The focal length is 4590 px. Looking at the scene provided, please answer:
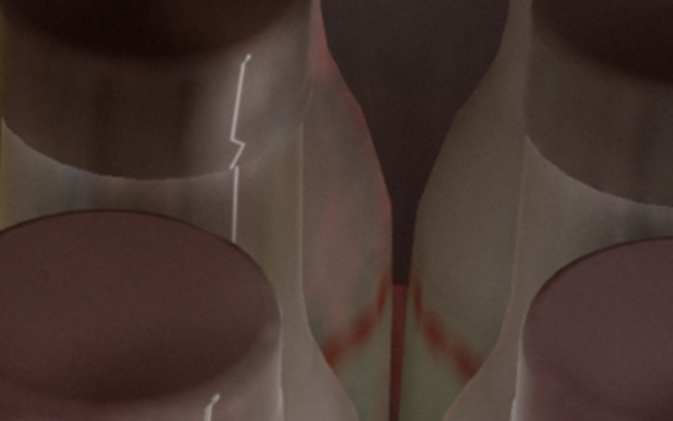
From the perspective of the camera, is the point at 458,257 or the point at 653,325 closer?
the point at 653,325

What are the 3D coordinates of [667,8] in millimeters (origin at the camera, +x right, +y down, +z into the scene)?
(41, -25, 568)

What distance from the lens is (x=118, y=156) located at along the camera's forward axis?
562 mm

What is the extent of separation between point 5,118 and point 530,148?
0.066 metres

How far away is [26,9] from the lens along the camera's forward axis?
1.849ft

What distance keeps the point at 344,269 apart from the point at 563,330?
0.147m

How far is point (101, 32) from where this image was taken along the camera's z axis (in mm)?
560

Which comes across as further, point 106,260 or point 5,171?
point 5,171

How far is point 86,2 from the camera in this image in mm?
565

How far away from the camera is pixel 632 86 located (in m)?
0.555

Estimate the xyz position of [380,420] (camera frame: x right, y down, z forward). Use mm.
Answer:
(7, 31, 689)

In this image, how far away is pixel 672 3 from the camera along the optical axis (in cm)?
56.8

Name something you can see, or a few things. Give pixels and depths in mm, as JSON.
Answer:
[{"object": "drink bottle", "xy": [103, 336], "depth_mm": 511}]

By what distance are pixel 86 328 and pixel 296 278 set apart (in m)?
0.084

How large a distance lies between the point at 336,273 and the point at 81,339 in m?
0.150

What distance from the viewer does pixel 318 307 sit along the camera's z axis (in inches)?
25.83

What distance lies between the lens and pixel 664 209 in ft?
1.850
